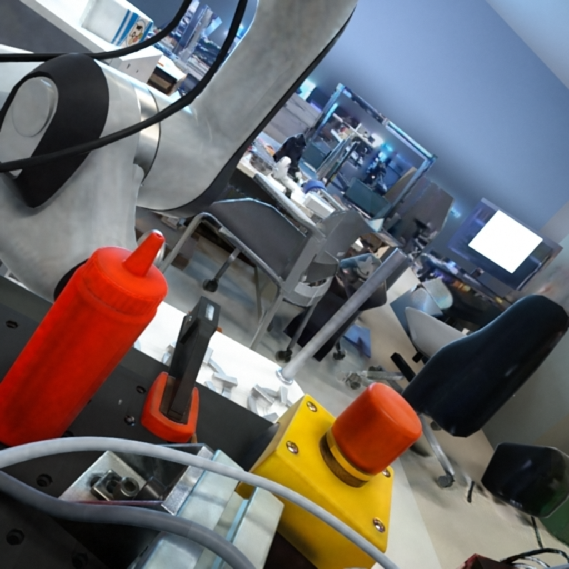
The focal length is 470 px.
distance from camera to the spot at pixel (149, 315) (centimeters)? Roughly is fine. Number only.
18
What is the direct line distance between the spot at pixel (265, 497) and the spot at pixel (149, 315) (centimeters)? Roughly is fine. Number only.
10
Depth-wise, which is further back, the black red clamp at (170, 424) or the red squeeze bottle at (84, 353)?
black red clamp
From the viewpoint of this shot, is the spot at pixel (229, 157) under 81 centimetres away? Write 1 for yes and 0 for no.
1
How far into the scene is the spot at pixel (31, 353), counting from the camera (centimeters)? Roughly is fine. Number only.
18
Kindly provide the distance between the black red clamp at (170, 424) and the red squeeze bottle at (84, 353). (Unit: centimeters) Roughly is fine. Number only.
9
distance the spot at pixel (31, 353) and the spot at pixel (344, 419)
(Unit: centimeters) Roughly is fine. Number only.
15
